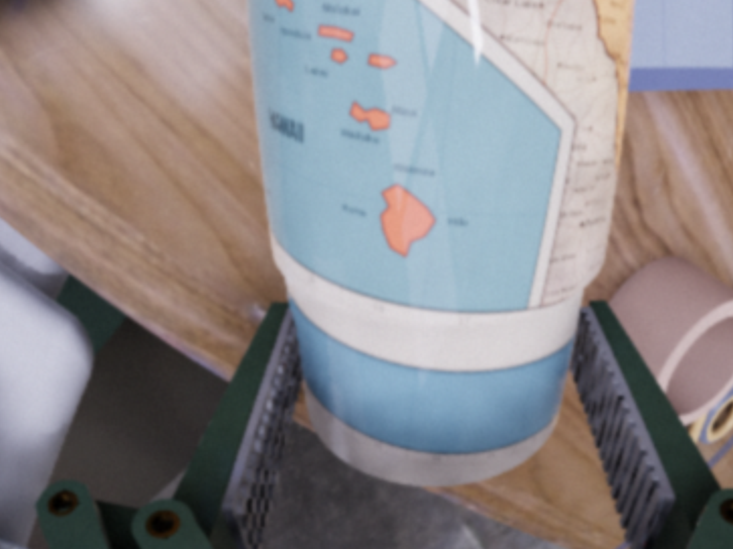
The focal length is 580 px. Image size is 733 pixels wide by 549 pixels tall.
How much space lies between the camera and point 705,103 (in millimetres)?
238

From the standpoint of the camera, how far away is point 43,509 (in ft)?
0.28

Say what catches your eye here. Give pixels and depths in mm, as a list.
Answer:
- rolled map (453, 95): 91 mm

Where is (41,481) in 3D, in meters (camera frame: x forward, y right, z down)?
(0.394, -0.259, 0.171)

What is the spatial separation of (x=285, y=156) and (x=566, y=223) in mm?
58

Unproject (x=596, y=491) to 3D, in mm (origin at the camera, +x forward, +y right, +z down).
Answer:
(366, 157, 158)

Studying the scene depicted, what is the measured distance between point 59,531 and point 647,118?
0.26m

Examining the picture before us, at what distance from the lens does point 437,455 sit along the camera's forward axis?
0.464ft

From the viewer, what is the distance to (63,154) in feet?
0.57

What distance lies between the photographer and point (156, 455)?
1.34 meters

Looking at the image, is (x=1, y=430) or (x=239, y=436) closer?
(x=239, y=436)

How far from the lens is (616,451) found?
115 mm

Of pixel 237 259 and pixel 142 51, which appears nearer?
pixel 142 51

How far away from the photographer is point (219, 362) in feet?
0.75

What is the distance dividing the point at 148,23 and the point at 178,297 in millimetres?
100

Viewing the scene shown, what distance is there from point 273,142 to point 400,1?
1.69 inches

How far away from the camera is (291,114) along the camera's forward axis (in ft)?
0.35

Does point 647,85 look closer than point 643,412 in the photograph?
No
